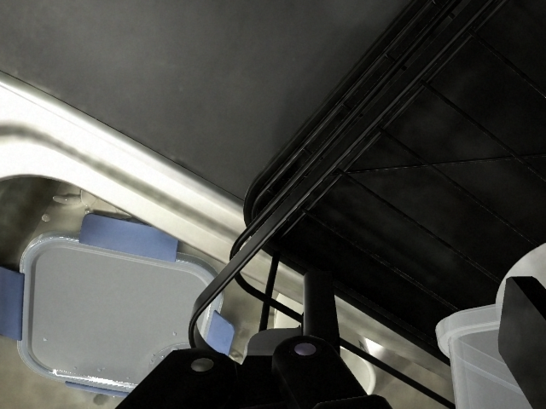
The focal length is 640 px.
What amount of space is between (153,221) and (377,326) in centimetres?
15.5

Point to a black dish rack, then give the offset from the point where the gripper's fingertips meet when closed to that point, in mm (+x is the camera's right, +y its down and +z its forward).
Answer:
(404, 83), offset (3, -61, 25)

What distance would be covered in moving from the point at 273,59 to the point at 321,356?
22.3cm

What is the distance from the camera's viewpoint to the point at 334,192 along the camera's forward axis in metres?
0.340

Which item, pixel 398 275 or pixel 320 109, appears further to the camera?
pixel 398 275

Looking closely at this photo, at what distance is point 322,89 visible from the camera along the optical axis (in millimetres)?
323

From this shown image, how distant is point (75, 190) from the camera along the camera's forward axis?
508 mm

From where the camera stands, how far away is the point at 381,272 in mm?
360

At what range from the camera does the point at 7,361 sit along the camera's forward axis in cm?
61.6

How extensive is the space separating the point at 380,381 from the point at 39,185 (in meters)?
0.338

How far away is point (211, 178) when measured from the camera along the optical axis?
0.353 meters

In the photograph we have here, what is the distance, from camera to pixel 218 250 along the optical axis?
1.239 ft

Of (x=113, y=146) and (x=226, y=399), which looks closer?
(x=226, y=399)

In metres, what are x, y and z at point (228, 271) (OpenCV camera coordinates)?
(-0.016, 0.024, 0.231)

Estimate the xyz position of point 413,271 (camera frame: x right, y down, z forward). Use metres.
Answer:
(0.080, 0.038, 0.365)

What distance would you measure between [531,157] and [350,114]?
0.132m

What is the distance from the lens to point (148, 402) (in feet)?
0.333

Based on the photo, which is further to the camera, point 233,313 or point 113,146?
point 233,313
